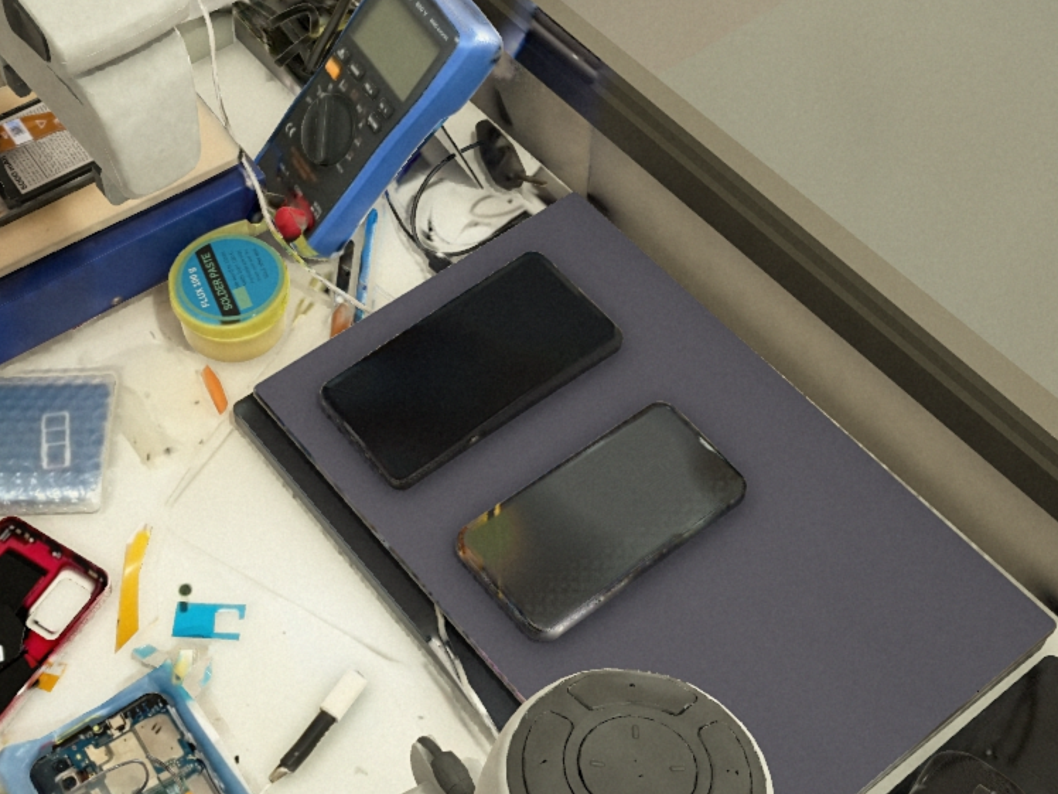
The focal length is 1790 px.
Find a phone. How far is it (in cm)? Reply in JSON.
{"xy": [583, 524], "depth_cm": 90.4}
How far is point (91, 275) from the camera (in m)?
0.994
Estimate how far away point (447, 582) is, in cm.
89.6
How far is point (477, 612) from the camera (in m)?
0.886
